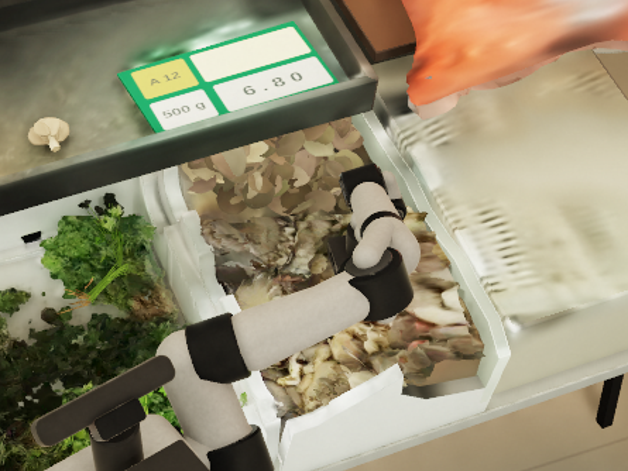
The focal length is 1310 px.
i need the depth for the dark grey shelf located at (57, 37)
7.3 feet
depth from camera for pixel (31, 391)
7.2 feet
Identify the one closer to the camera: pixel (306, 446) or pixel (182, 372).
pixel (182, 372)
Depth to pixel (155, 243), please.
7.7 feet
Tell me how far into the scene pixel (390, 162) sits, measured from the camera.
7.6 feet
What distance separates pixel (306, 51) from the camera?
7.4 feet
